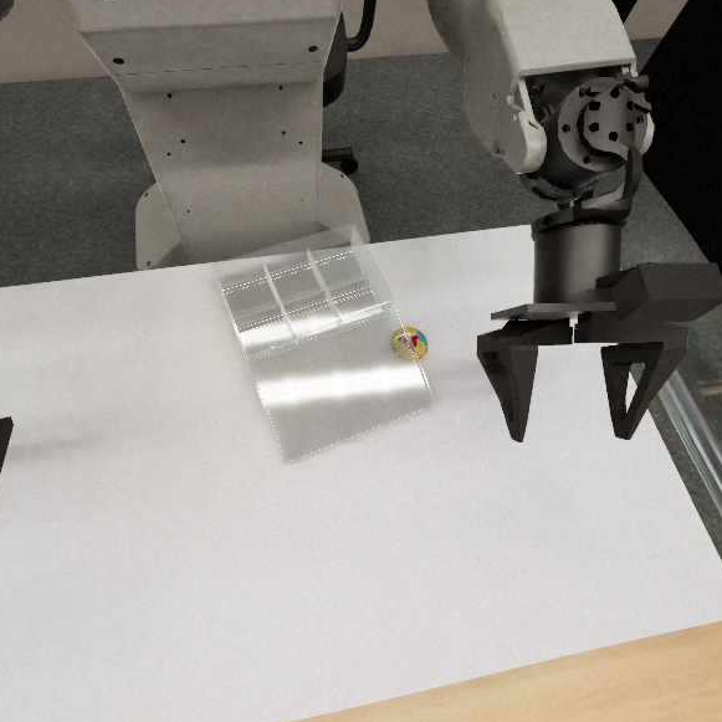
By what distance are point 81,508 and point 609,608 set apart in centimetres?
52.4

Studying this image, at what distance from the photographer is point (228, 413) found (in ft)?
1.48

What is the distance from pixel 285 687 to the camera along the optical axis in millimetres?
345

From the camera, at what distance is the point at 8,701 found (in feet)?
1.03

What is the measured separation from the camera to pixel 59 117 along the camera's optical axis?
1505 mm

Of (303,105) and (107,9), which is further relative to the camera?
(303,105)

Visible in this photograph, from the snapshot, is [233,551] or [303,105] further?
[303,105]

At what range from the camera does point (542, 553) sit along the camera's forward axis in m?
0.42

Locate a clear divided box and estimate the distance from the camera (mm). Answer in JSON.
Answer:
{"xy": [328, 372], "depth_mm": 461}

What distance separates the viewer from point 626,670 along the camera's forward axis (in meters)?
0.41

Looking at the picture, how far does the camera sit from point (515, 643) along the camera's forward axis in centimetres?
38.5

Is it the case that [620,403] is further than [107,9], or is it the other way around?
[620,403]

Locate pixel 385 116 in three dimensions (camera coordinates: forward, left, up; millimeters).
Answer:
(1678, -76, 895)

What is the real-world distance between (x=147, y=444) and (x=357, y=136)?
1.50 m

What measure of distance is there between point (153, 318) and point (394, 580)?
397 millimetres

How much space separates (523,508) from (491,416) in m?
0.10

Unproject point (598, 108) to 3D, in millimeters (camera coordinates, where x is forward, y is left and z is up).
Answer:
(304, -152, 160)

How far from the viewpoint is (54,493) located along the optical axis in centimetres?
39.3
